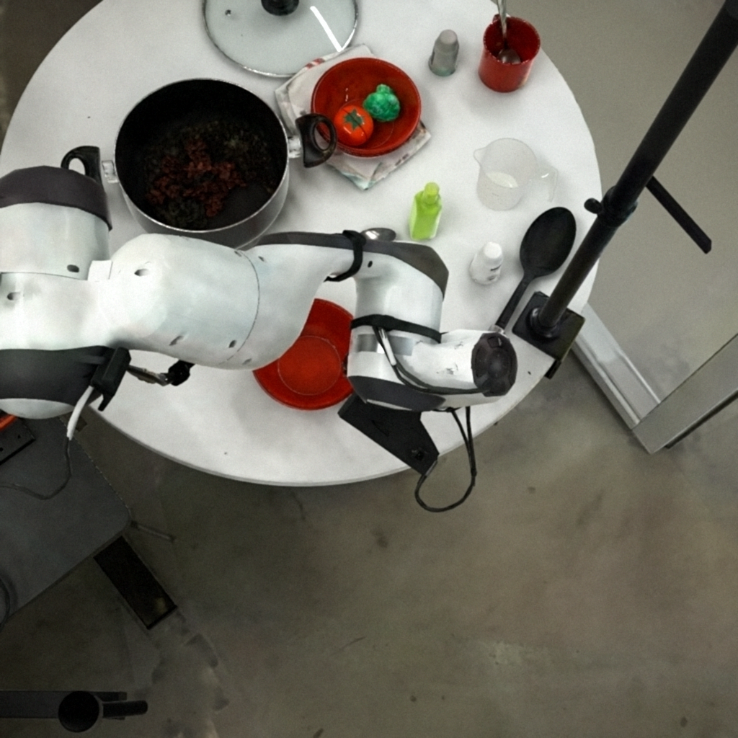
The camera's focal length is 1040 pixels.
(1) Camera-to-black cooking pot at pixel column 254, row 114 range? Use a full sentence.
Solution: The black cooking pot at pixel column 254, row 114 appears at a camera distance of 153 centimetres.
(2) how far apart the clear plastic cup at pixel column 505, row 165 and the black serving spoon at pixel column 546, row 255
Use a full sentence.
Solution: Between the clear plastic cup at pixel column 505, row 165 and the black serving spoon at pixel column 546, row 255, the distance is 15 centimetres.
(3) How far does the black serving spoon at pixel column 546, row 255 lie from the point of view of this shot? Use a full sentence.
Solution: The camera depth at the black serving spoon at pixel column 546, row 255 is 154 centimetres.
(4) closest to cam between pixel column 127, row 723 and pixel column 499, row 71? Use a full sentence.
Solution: Depth-wise, of pixel column 127, row 723 and pixel column 499, row 71, the nearer is pixel column 499, row 71.
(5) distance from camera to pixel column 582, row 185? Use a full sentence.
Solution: The camera is separated from pixel column 582, row 185 by 159 centimetres.
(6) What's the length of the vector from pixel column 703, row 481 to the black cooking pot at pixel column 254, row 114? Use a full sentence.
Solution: Taking depth into account, pixel column 703, row 481 and the black cooking pot at pixel column 254, row 114 are 126 centimetres apart.
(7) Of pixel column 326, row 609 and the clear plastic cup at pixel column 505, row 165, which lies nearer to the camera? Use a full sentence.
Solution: Between pixel column 326, row 609 and the clear plastic cup at pixel column 505, row 165, the one that comes first in depth is the clear plastic cup at pixel column 505, row 165.
